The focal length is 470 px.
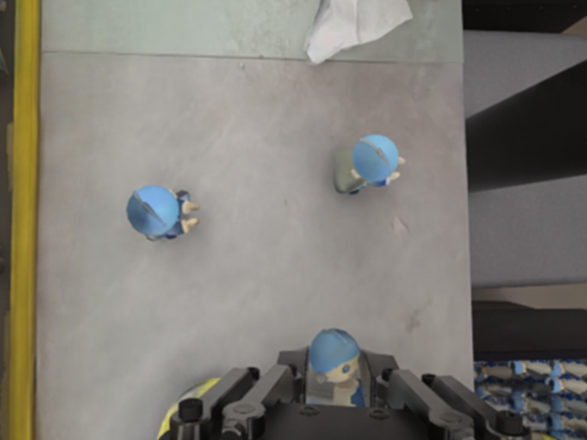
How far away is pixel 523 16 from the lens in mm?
942

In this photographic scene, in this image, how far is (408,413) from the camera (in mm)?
135

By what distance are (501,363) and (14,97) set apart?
2.241ft

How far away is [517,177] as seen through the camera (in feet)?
2.110

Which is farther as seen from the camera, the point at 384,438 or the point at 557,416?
the point at 557,416

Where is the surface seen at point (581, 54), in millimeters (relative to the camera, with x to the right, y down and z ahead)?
(545, -313, 872)

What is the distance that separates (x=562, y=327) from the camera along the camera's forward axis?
2.372ft

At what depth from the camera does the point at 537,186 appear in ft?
2.803

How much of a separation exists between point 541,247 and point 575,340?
24.0 centimetres

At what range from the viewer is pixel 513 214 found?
847mm

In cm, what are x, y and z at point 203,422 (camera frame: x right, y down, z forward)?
(-2.2, 4.9, 11.4)

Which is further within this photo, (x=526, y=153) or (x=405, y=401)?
(x=526, y=153)

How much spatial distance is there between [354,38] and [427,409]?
0.232 m

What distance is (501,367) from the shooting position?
26.58 inches

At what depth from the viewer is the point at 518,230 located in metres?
0.847

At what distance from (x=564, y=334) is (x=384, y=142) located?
2.000 ft

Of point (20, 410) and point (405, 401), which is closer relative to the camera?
point (405, 401)
